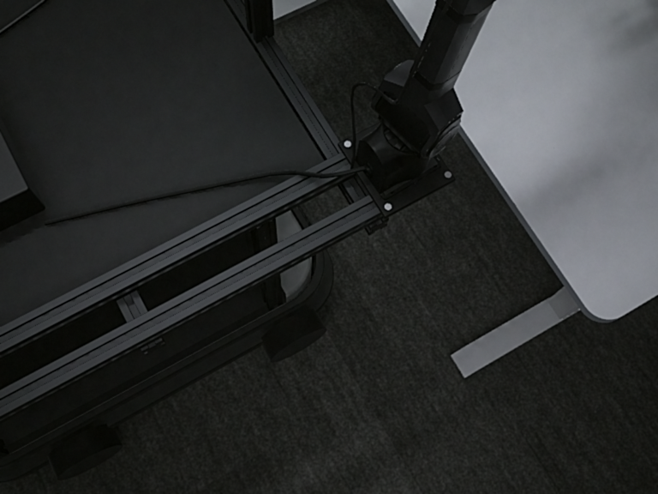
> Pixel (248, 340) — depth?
164 centimetres
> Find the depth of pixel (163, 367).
150 centimetres
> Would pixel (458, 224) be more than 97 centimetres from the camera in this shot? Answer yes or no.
yes
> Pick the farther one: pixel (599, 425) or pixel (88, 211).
pixel (599, 425)
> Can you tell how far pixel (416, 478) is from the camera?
165 centimetres
